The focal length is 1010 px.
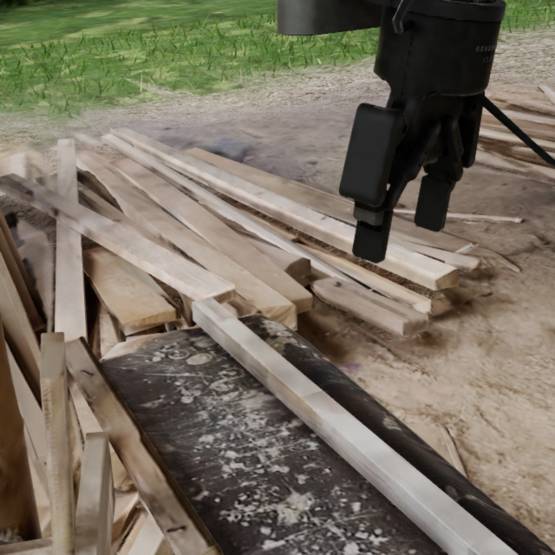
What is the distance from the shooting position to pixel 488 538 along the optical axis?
70.9 centimetres

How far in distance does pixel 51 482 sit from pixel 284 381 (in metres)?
0.301

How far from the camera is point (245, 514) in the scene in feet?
2.562

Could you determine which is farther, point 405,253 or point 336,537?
point 405,253

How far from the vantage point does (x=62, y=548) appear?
711mm

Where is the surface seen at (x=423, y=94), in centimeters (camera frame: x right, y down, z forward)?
(9.1, -11.4, 62.7)

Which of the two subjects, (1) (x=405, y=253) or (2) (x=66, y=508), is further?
(1) (x=405, y=253)

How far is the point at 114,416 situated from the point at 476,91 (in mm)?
441

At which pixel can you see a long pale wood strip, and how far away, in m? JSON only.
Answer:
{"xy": [334, 235], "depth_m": 2.642}

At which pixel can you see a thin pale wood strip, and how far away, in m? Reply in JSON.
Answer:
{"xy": [420, 506], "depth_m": 0.750}

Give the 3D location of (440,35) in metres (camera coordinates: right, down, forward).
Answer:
(0.098, -0.146, 0.611)

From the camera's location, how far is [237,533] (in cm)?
76.0

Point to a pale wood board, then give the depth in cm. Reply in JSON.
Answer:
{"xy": [101, 226], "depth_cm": 247.2}

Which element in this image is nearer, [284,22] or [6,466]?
[284,22]

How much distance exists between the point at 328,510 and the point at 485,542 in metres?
0.130

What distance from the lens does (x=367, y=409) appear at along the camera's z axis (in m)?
0.921

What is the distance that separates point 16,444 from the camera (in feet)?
2.810

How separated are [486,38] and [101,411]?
0.483 m

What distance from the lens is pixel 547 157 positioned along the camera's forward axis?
2.277 feet

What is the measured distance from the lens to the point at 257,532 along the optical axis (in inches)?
29.95
